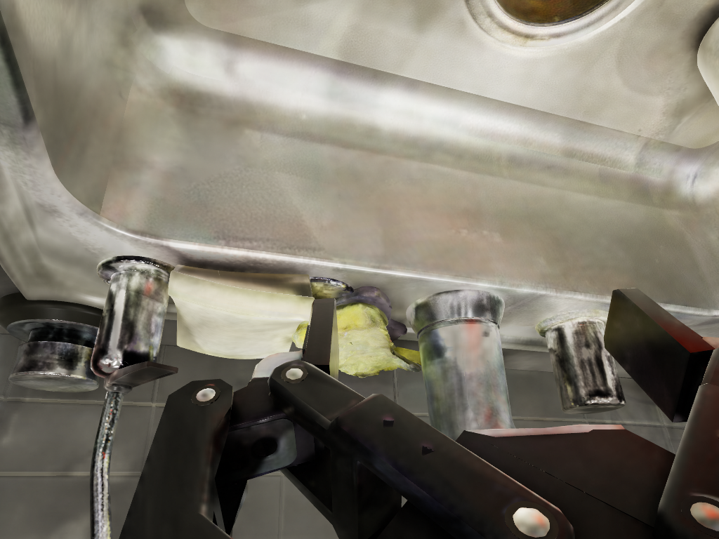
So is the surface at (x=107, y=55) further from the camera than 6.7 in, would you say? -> yes
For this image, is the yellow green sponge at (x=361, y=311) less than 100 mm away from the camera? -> no
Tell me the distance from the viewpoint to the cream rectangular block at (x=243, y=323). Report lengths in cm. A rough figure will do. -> Close to 27 cm.
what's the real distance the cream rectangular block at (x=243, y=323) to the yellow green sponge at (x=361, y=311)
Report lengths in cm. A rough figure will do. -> 7 cm
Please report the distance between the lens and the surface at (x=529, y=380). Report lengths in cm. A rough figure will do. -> Roughly 48 cm from the viewpoint.
